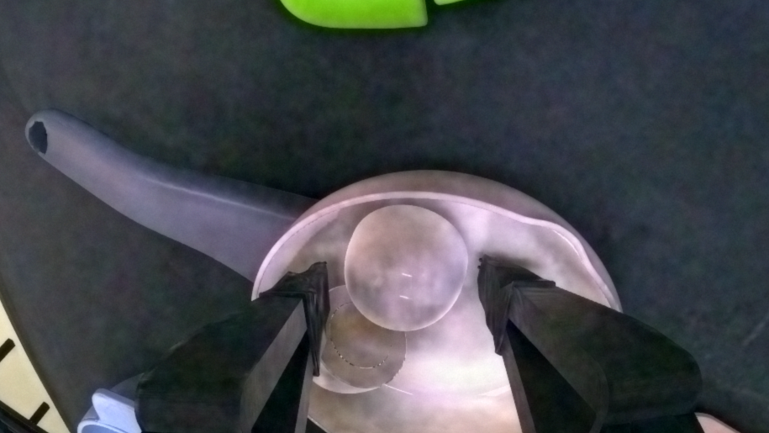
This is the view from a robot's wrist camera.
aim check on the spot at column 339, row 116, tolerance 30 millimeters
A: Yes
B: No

B: No

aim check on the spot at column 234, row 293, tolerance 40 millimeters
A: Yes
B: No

B: No

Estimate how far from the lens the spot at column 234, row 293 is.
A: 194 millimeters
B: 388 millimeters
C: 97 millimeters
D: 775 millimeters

A: 194 millimeters

